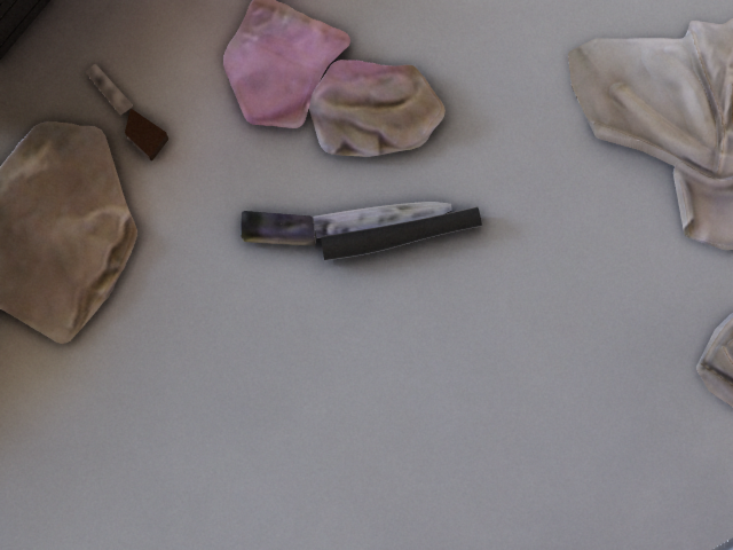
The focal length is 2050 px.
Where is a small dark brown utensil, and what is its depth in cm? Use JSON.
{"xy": [149, 147], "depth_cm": 188.3}
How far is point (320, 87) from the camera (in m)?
1.888
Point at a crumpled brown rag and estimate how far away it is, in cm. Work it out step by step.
Location: (67, 246)
Edge pixels: (68, 123), (68, 342)
Size in pixels = 342 - 123 = 219 px
Actual size: about 20.7 cm
Distance = focal length * actual size / size in pixels = 2050 * 20.7 / 219 = 193.8 cm
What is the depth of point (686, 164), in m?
1.827
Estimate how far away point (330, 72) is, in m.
1.891
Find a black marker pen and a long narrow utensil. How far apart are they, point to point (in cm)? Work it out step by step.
Black marker pen: at (459, 218), depth: about 183.3 cm
Long narrow utensil: at (343, 224), depth: about 183.9 cm
Difference across the image: about 10.5 cm
Depth difference = 183.9 - 183.3 = 0.6 cm
Total distance = sqrt(difference across the image^2 + depth difference^2) = sqrt(10.5^2 + 0.6^2) = 10.5 cm
